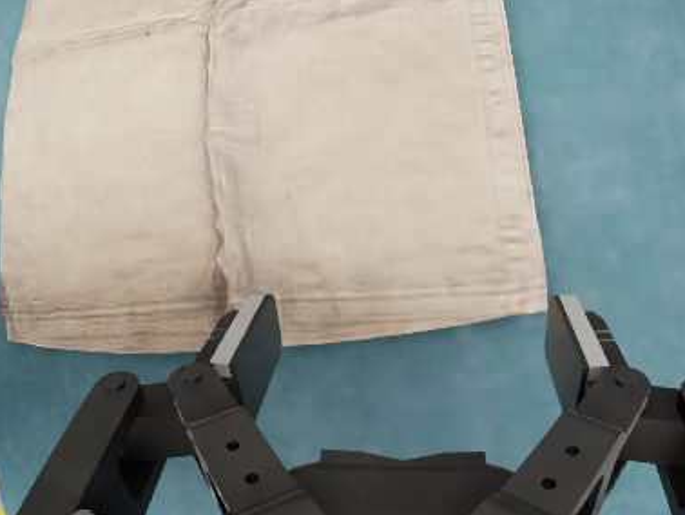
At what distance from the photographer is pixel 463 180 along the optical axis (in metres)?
0.345

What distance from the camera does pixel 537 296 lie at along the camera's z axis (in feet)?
1.111

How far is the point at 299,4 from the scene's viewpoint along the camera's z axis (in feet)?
1.180

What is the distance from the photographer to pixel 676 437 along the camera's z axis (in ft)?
0.312

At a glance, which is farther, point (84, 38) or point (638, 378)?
point (84, 38)

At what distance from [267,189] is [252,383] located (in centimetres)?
24.3

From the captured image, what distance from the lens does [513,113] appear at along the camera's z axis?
1.121 feet

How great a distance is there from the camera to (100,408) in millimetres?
107

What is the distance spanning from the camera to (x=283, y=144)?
363 mm

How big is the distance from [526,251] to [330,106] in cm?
16.8

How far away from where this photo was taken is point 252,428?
95 millimetres

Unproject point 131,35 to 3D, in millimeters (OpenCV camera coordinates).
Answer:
(-176, -171, 379)

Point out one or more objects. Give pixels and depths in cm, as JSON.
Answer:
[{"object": "tan skirt", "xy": [154, 44], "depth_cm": 37.4}]

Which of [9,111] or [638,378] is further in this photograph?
[9,111]

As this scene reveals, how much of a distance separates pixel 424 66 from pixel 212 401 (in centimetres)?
30.4

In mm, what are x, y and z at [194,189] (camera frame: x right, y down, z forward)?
(-106, -46, 368)

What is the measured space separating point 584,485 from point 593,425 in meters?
0.015

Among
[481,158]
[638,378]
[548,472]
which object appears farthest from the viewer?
[481,158]
